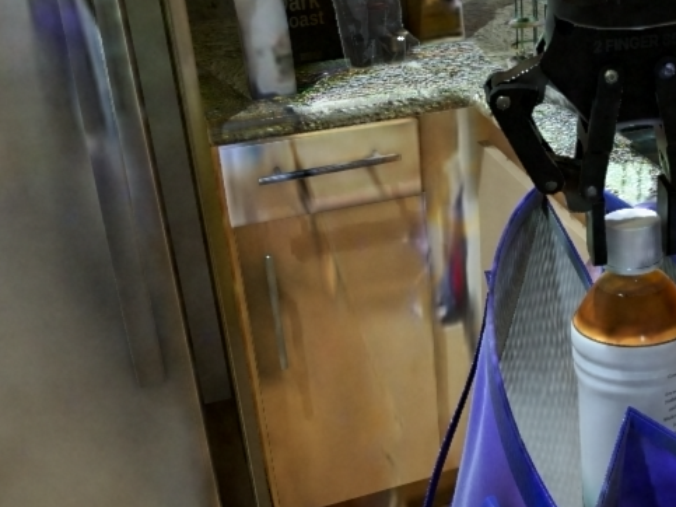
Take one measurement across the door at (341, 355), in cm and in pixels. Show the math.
Actual span: about 29.5 cm
Edge pixels: (257, 370), (433, 340)
Span in pixels = sqrt((433 - 257)^2 + (370 - 340)^2) = 179 px
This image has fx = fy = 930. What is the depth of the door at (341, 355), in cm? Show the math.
Distance = focal length * actual span / span in pixels = 930 * 29.5 / 179 = 153.3 cm
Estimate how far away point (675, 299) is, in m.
0.468
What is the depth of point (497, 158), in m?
1.398
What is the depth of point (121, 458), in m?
1.312
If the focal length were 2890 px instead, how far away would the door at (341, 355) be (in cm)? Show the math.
Distance = focal length * actual span / span in pixels = 2890 * 29.5 / 179 = 476.3 cm
